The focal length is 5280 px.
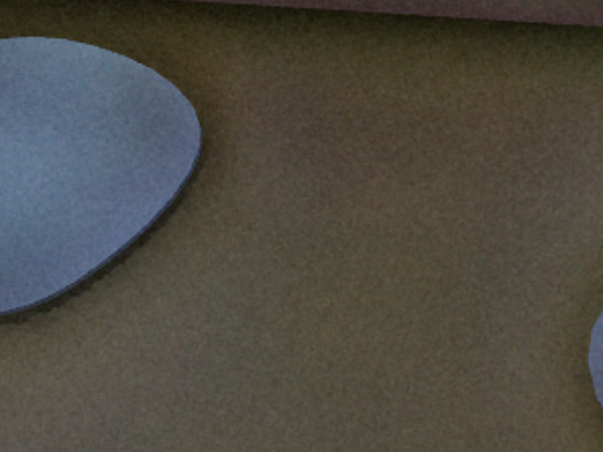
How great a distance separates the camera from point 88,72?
0.534 metres

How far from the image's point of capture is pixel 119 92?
20.93 inches

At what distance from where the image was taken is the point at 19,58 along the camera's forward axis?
0.538 metres

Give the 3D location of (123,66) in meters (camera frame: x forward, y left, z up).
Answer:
(0.534, 0.018, 0.016)

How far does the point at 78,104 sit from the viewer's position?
1.745 feet

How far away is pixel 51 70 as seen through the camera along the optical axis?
0.536 m

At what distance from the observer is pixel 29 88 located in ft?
1.755

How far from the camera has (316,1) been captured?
0.532 meters

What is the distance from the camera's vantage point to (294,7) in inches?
21.03

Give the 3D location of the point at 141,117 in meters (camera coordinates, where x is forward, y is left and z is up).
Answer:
(0.529, 0.016, 0.011)

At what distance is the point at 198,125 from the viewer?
526 mm
